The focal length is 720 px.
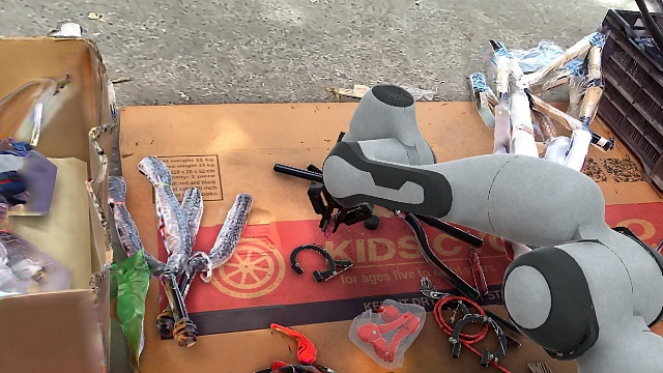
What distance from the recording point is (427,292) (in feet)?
5.114

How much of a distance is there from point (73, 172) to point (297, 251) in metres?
0.502

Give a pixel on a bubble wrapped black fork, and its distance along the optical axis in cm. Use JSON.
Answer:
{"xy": [181, 237], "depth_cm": 149.0}

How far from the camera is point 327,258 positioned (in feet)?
5.161

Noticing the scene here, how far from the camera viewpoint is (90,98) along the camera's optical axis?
1.523 m

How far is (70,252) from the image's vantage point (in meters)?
1.345

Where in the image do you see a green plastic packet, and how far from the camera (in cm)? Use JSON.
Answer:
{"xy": [131, 308], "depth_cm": 128.7}

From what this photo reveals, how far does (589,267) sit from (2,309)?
29.26 inches

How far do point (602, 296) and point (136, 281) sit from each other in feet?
2.896

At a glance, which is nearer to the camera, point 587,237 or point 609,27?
point 587,237

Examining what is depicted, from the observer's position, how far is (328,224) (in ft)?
4.421

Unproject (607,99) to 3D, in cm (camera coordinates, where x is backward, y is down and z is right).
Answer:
(-215.1, -25.7, 82.1)

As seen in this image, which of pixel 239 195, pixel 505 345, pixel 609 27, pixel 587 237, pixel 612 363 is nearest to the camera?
pixel 612 363

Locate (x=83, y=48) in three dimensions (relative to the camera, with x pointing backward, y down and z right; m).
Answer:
(-1.437, -0.275, -0.493)

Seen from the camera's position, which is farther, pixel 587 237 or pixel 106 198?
pixel 106 198

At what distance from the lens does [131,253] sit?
1464 millimetres

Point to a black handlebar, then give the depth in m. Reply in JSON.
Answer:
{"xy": [460, 282], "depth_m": 1.566}

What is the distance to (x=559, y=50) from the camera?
8.018ft

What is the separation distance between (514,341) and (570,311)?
786 millimetres

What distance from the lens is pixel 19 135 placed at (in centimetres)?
153.0
